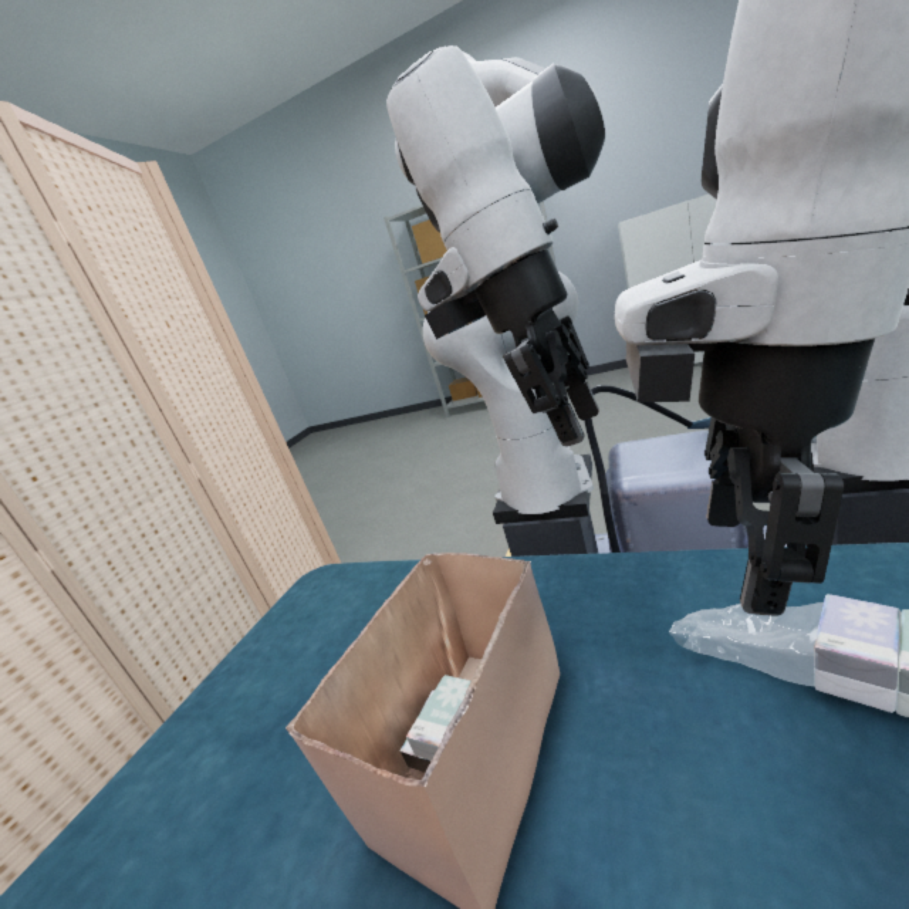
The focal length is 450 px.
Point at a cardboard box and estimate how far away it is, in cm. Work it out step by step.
Location: (348, 722)
Opposite edges: (321, 682), (539, 748)
Size in pixels = √((539 − 321)² + (748 − 682)²) = 228 px
Actual size ≈ 21.2 cm
Distance from the camera = focal length × actual size ÷ size in pixels = 450 × 21.2 ÷ 228 = 41.8 cm
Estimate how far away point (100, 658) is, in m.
0.916
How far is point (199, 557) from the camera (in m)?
1.183
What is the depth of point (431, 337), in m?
0.718
